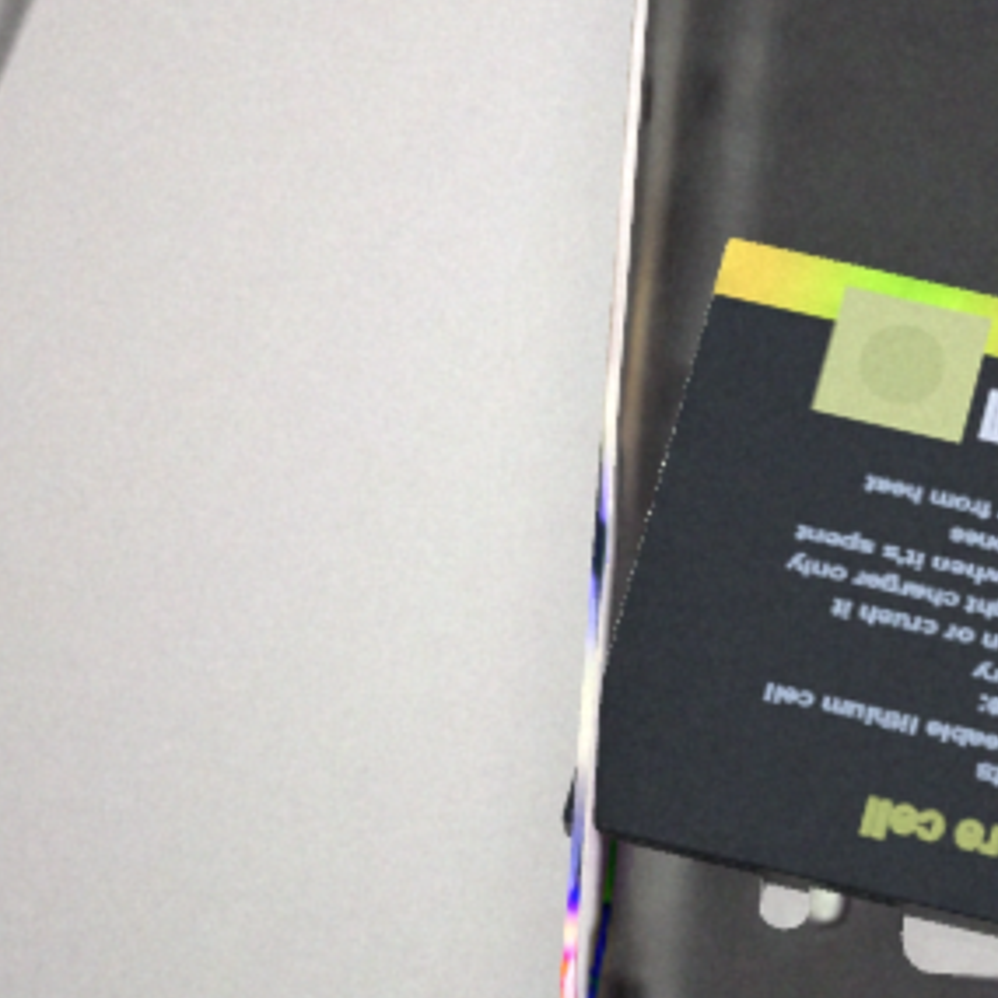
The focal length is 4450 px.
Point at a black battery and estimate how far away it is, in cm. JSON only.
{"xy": [786, 691], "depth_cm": 39.8}
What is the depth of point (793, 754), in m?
0.396
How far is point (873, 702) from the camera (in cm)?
39.8
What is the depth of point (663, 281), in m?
0.418
